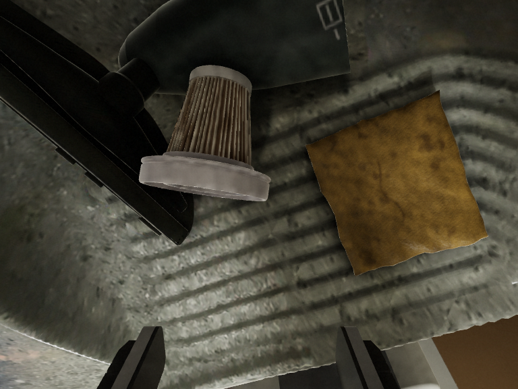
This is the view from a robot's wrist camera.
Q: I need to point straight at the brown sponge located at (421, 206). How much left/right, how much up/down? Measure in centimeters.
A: 14.5 cm right / 1.2 cm up
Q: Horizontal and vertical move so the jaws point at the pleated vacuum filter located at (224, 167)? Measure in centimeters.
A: 1.9 cm left / 5.8 cm up
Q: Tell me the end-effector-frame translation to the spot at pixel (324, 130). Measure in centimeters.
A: 6.4 cm right / 7.4 cm up / 17.5 cm forward
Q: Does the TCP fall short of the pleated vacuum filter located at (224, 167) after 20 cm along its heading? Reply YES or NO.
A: NO
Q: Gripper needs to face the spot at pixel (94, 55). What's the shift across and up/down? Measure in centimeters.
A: 16.2 cm left / 14.3 cm up
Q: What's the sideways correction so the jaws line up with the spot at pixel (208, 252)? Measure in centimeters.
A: 4.7 cm left
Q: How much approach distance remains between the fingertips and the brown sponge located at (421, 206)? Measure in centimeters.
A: ~14.0 cm
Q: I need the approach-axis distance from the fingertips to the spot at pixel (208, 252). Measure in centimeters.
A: ~17.0 cm
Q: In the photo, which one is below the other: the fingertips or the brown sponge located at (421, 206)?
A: the fingertips
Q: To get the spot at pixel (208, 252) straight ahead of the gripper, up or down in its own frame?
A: down
